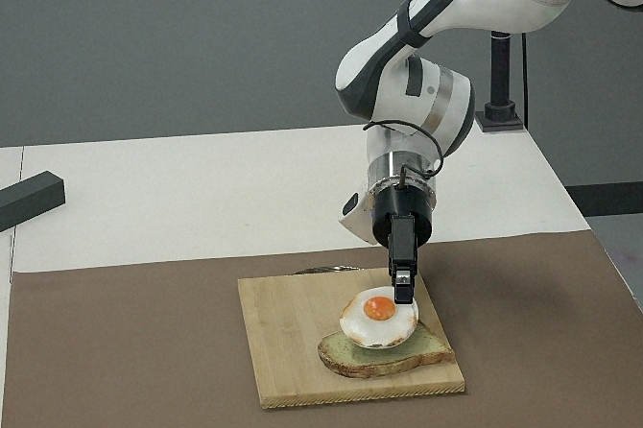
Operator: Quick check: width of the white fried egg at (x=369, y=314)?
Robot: Around 0.3 feet
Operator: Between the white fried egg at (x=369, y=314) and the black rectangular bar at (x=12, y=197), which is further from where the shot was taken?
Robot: The black rectangular bar
